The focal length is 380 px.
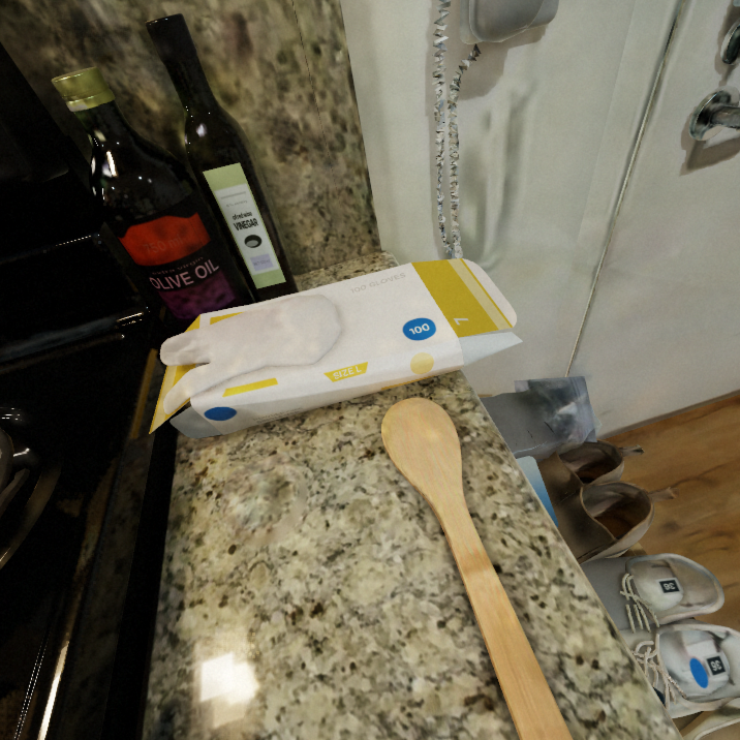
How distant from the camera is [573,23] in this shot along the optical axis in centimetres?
42.4

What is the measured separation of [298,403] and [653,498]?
0.506 metres

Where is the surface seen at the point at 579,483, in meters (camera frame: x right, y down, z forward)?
(0.304, 0.164, 0.542)

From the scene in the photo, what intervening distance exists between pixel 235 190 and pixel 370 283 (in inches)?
6.20

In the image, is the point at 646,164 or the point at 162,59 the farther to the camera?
the point at 646,164

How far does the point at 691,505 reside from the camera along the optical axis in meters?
1.006

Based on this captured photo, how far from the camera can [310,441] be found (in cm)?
33.6

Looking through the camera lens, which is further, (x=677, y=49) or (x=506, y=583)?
(x=677, y=49)

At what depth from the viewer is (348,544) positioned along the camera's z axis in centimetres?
27.0

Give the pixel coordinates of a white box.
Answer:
[372, 309]

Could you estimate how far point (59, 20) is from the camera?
0.324 meters

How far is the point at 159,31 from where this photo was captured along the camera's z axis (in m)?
0.299

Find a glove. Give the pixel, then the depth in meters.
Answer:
(263,326), 0.343 meters

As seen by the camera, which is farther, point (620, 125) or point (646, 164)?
point (646, 164)

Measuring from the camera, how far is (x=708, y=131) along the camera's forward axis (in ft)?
1.717

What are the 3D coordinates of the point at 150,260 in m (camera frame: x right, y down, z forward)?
(-0.205, -0.102, 0.359)

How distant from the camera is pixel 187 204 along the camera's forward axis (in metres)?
0.348

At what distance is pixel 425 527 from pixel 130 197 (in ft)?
1.161

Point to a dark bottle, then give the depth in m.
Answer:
(233,194), 0.375 m

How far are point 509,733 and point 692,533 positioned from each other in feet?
3.649

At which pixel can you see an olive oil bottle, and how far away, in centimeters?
[166, 199], 33.3 centimeters
